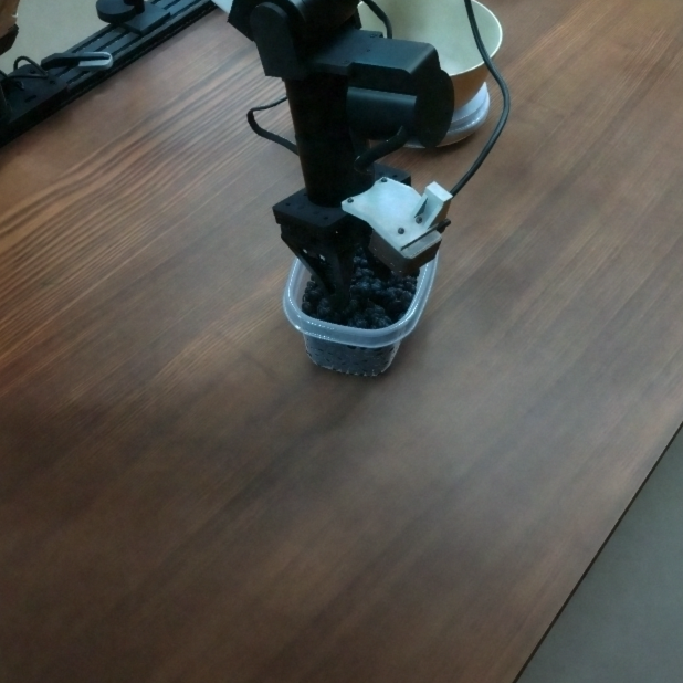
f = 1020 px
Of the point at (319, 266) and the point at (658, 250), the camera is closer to the point at (319, 266).
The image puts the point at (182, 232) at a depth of 102.2 centimetres.
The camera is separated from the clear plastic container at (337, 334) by 83.9 centimetres.
